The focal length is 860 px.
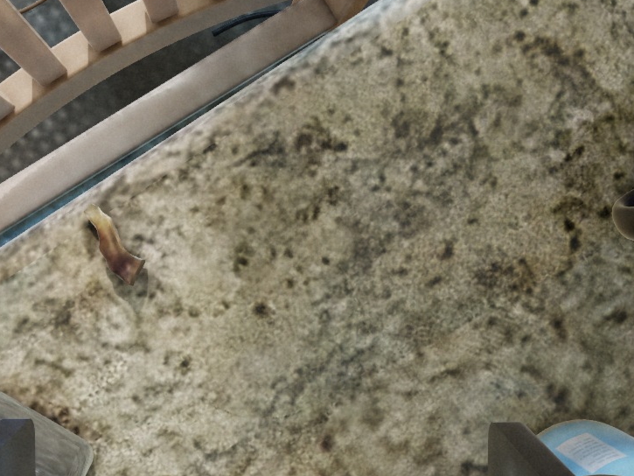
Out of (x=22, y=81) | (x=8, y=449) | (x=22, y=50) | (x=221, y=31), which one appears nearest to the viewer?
(x=8, y=449)

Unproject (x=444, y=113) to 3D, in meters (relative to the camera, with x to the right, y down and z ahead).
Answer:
(0.058, -0.056, 0.389)

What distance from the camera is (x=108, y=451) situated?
1.230 ft

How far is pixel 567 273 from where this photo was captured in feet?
1.30

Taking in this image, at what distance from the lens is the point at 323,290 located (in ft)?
1.26

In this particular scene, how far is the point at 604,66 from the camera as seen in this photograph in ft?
1.30

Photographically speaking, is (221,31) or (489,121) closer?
(489,121)

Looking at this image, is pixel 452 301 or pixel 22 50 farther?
pixel 22 50

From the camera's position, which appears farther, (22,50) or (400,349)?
(22,50)

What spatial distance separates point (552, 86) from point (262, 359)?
0.592 ft

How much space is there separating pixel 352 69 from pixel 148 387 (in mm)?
168

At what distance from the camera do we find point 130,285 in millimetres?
374

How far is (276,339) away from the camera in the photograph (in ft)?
1.25

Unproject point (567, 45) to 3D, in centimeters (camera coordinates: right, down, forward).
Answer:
(11.4, -8.8, 39.5)

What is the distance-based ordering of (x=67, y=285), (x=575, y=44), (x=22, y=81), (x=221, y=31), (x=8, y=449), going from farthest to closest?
1. (x=221, y=31)
2. (x=22, y=81)
3. (x=575, y=44)
4. (x=67, y=285)
5. (x=8, y=449)

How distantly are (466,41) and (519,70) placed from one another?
27 mm

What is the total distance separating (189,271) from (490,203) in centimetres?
13.9

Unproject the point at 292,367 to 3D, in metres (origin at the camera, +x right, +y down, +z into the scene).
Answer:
(-0.011, 0.058, 0.384)

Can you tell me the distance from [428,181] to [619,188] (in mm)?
89

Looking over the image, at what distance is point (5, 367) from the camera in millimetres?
369

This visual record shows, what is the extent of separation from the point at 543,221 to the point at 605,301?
47mm

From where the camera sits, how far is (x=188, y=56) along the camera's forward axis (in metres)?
1.33

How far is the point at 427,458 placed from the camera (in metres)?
0.39
